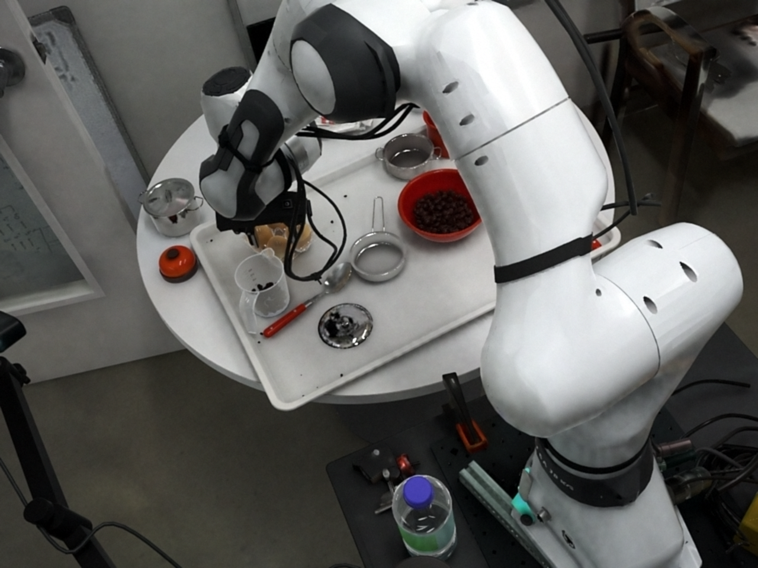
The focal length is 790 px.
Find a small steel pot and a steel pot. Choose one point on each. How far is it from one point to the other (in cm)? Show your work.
Small steel pot: pixel (411, 163), depth ~ 154.0 cm
Steel pot: pixel (183, 223), depth ~ 148.2 cm
Difference in the image plane ~ 44.7 cm
Depth difference = 154.0 - 148.2 = 5.8 cm
Distance = sqrt(difference in the image plane**2 + depth difference**2) = sqrt(44.7**2 + 5.8**2) = 45.1 cm
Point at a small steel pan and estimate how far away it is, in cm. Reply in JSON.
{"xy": [383, 261], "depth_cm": 139.7}
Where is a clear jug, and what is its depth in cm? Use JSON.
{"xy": [256, 267], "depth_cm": 135.1}
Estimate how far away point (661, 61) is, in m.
2.13
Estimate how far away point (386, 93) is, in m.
0.67
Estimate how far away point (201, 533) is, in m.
1.90
